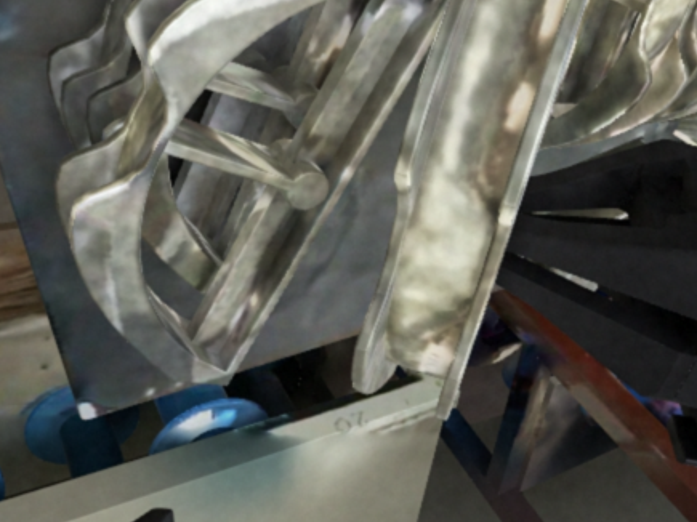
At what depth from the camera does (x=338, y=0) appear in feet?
0.935

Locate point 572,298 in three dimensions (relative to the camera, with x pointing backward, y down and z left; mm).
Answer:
(-199, 10, -61)

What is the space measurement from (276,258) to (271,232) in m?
0.012

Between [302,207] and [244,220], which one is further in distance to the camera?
[244,220]

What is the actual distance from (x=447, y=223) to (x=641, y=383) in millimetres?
70

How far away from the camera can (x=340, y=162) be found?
282mm

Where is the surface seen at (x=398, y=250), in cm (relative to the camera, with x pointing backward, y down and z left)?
(-20.4, -0.3, -1.4)

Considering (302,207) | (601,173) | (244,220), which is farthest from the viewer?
(244,220)

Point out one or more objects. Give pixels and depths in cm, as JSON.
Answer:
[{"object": "grey metal casting", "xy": [473, 90], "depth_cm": 18.5}]

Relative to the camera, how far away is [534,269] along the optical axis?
0.207 metres

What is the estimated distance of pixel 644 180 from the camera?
0.709ft

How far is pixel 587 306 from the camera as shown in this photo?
0.198 metres

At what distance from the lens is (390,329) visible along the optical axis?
0.228m

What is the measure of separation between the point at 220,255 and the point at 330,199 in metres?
0.074

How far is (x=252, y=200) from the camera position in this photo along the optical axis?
0.321 m

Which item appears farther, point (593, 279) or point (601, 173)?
point (601, 173)

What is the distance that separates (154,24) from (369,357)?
127 millimetres

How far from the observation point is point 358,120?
0.279 m
